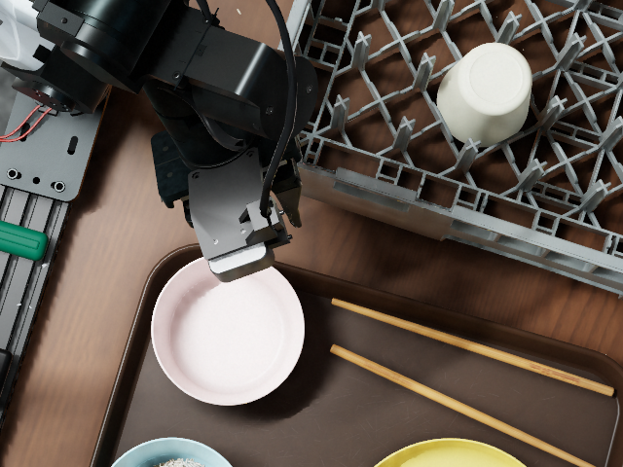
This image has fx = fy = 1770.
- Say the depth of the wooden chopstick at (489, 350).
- The depth of the wooden chopstick at (489, 350) is 1.42 m.
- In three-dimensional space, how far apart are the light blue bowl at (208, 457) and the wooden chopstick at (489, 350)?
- Measured in 3D, the distance from the light blue bowl at (208, 457) to the wooden chopstick at (489, 350) is 0.24 m.
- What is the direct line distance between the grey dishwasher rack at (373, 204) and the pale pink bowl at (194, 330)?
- The Euclidean distance from the grey dishwasher rack at (373, 204) to the pale pink bowl at (194, 330) measures 0.18 m.
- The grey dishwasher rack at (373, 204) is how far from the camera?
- The distance from the camera to the grey dishwasher rack at (373, 204) comes out to 1.40 m.
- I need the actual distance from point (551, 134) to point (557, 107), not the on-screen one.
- Between point (551, 134) and point (557, 107), the distance is 0.07 m.
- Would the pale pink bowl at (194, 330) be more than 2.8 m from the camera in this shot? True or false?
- false
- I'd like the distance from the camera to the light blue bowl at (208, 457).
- The photo places the light blue bowl at (208, 457) at a depth of 1.38 m.
